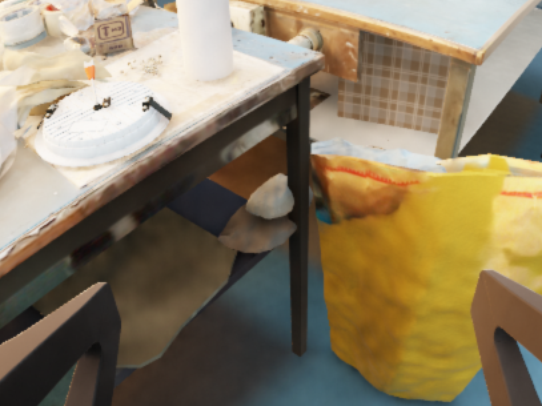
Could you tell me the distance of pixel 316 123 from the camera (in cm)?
121.3

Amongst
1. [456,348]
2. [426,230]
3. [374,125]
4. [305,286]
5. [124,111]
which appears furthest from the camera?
[374,125]

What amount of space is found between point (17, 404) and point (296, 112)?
71.9 cm

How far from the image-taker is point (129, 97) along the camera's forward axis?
1.884ft

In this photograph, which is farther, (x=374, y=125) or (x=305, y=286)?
(x=374, y=125)

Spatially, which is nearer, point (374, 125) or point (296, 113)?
point (296, 113)

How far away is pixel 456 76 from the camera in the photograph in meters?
0.81

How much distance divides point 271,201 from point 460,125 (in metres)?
0.39

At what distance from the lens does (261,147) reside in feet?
6.48

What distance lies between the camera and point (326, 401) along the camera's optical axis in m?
1.14

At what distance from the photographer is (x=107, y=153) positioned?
0.52m

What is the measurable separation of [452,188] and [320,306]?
77.1 centimetres

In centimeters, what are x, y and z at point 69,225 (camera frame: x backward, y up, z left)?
(-47.6, -2.3, 20.9)

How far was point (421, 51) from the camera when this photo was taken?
103.5cm

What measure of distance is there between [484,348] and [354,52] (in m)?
0.90

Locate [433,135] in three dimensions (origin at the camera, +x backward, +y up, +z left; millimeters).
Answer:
(-1157, 170, -405)

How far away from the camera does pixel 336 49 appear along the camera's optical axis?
95.7 cm
